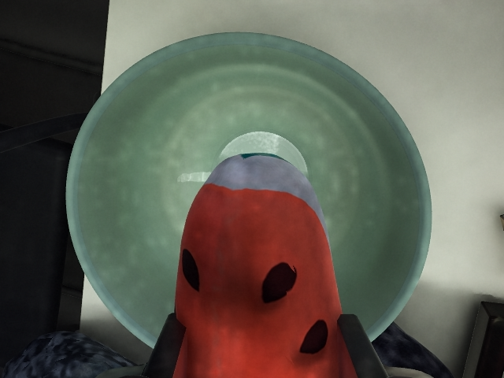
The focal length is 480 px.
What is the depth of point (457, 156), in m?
0.279
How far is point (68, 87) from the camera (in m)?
1.112
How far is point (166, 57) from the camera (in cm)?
19.8
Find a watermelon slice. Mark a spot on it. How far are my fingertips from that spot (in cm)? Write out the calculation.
Where the fingertips would meet: at (261, 341), depth ≈ 14.1 cm
Watermelon slice: at (251, 308), depth ≈ 11.4 cm
Forward = object depth - fingertip depth = 11.4 - 14.1 = -2.7 cm
Right of the fingertips ≈ -0.3 cm
Down from the fingertips ≈ -1.6 cm
Straight-line distance = √(forward² + right² + down²) = √((-2.7)² + (-0.3)² + (-1.6)²) = 3.2 cm
